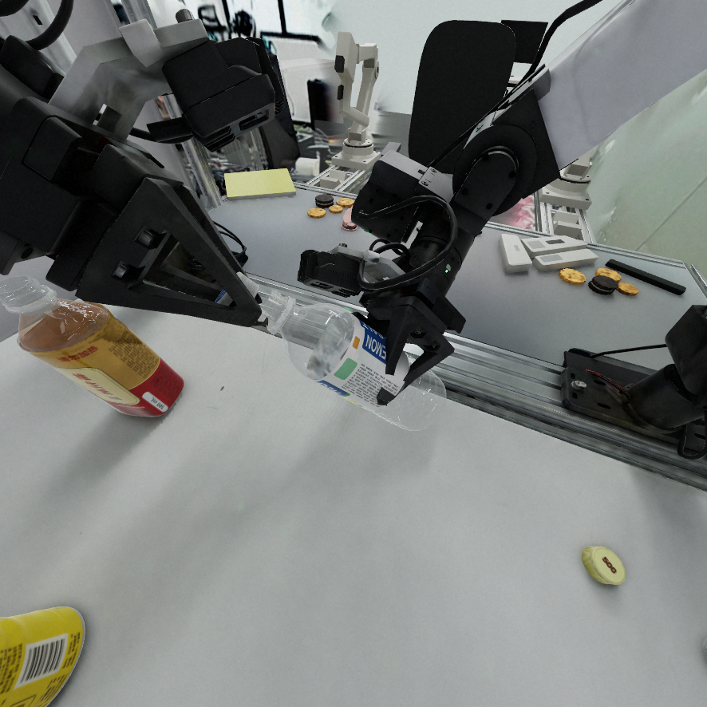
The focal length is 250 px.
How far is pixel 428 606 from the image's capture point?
0.209m

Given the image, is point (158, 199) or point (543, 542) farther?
point (543, 542)

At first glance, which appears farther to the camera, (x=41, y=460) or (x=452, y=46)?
(x=452, y=46)

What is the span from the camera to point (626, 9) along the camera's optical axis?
0.448ft

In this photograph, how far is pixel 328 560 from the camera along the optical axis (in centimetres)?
23.5

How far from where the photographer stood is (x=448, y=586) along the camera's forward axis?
8.59 inches

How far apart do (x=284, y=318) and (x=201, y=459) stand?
0.776 ft

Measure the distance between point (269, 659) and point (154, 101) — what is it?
3.059 ft

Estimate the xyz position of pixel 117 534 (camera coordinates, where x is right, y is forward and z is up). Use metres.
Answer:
(-0.238, 0.256, -0.191)

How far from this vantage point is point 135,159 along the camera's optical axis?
12.5 cm

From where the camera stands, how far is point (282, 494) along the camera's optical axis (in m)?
0.275

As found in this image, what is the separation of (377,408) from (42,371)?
50.6 cm

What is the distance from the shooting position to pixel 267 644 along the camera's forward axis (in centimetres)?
19.9

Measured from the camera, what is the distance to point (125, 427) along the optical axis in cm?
33.2

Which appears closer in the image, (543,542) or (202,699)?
(202,699)

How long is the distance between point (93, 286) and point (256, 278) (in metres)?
0.411

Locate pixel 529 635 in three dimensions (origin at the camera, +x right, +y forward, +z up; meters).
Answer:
(0.160, 0.194, -0.256)
